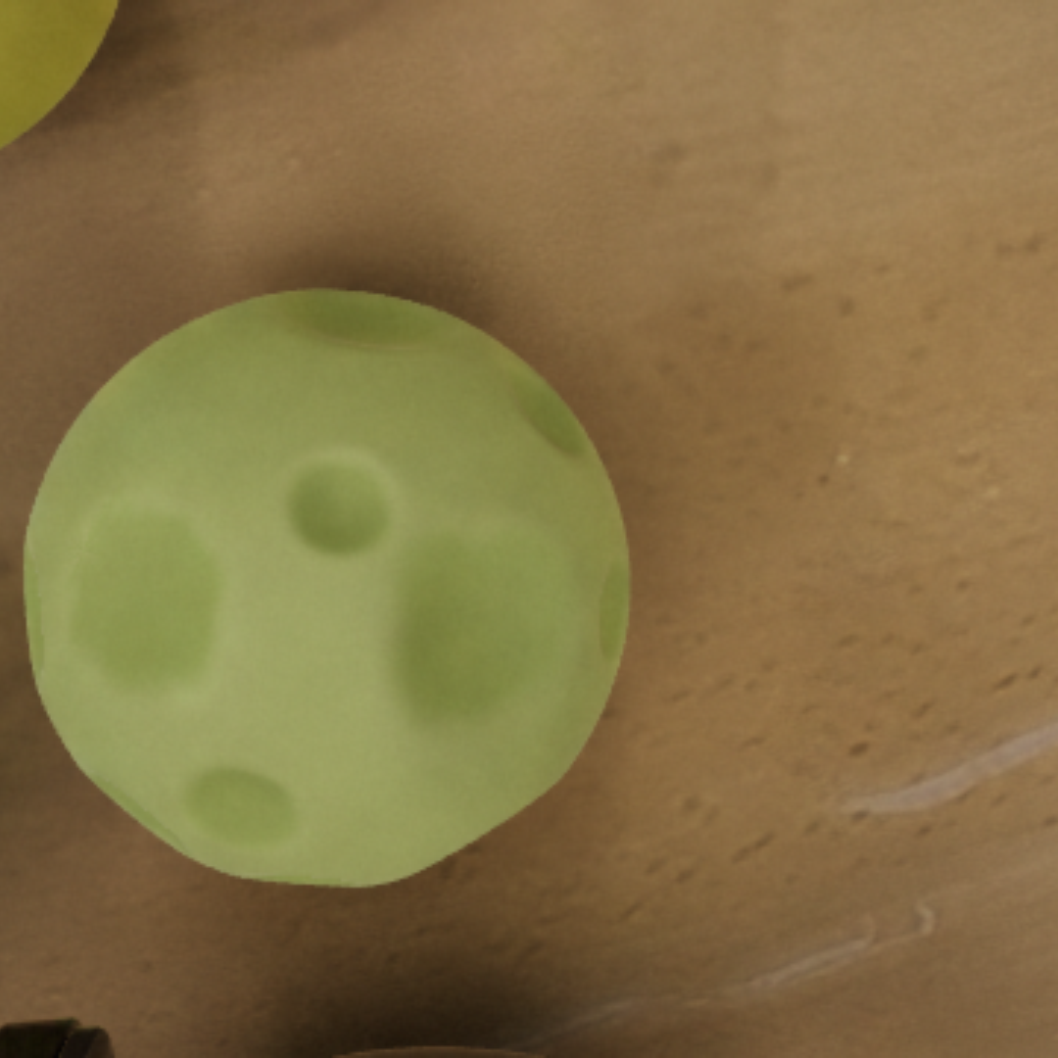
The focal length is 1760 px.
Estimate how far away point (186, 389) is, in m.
0.171
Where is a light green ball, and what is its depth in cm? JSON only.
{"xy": [427, 592], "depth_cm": 16.7}
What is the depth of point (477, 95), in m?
0.208
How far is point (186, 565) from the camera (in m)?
0.166
